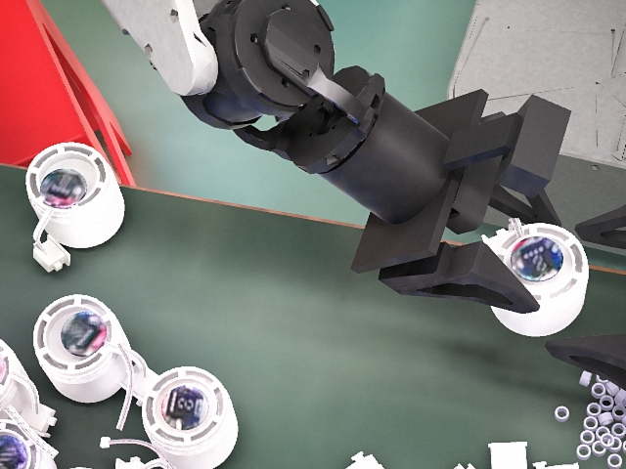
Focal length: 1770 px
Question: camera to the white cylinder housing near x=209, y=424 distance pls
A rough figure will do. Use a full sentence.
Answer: Seen from the camera, the white cylinder housing near x=209, y=424 lies at a depth of 41 in.

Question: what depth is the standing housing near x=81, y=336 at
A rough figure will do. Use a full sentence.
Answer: The standing housing near x=81, y=336 is at a depth of 42 in.

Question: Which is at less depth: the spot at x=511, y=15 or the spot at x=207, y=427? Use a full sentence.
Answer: In this photo, of the spot at x=511, y=15 and the spot at x=207, y=427, the one closer to the camera is the spot at x=207, y=427.

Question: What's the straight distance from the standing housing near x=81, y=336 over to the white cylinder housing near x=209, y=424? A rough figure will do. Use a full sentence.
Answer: The actual distance between the standing housing near x=81, y=336 and the white cylinder housing near x=209, y=424 is close to 4 in.

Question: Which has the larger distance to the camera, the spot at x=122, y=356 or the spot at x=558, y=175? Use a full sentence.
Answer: When the spot at x=122, y=356 and the spot at x=558, y=175 are compared by camera distance, the farther is the spot at x=558, y=175.

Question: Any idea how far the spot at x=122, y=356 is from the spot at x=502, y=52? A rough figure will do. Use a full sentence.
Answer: As the crow flies, the spot at x=122, y=356 to the spot at x=502, y=52 is 34 in.

